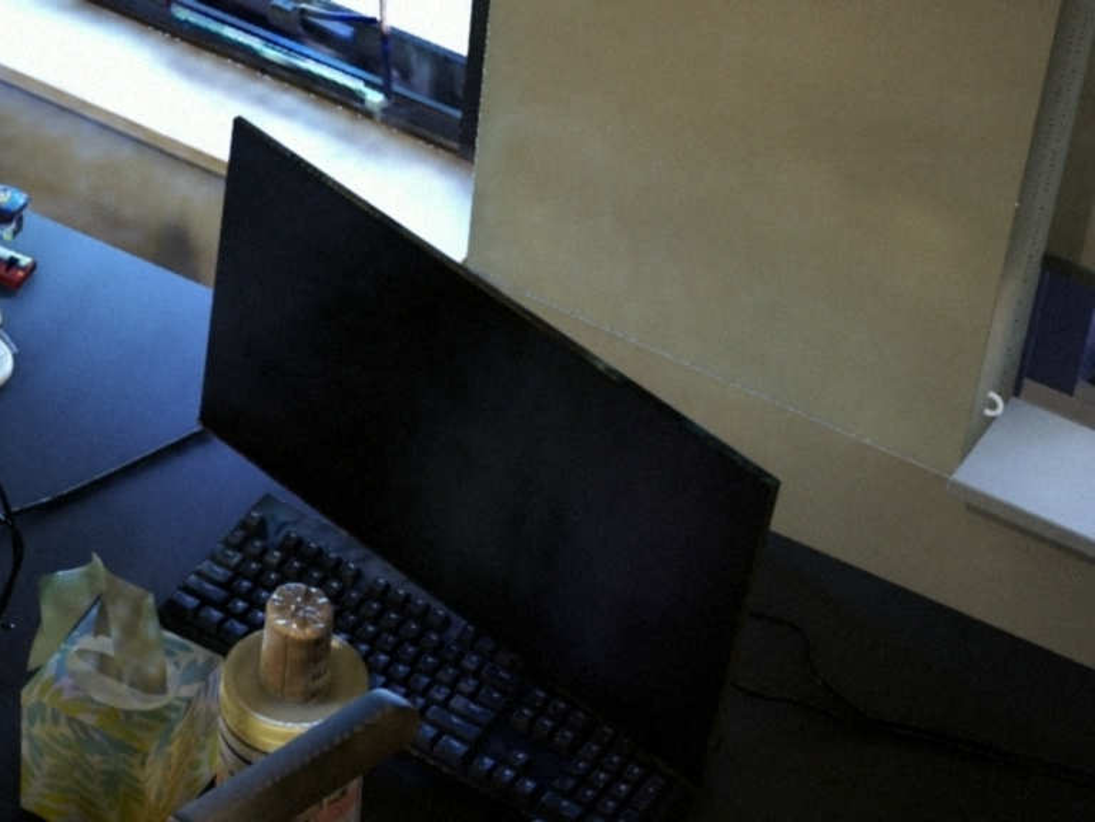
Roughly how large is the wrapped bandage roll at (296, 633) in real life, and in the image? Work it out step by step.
Physical size ≈ 8.7 cm
Edge pixels: (293, 703), (299, 583)
Size in the image = √((299 - 293)² + (703 - 583)²) = 120 px
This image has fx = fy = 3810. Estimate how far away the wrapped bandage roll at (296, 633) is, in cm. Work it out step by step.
Depth = focal length · physical size / size in the image = 3810 · 8.7 / 120 = 276.2 cm
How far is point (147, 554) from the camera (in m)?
3.116
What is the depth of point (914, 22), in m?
2.936
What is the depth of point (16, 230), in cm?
332.0
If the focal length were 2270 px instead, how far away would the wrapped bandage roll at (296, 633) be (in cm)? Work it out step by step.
Depth = focal length · physical size / size in the image = 2270 · 8.7 / 120 = 164.6 cm
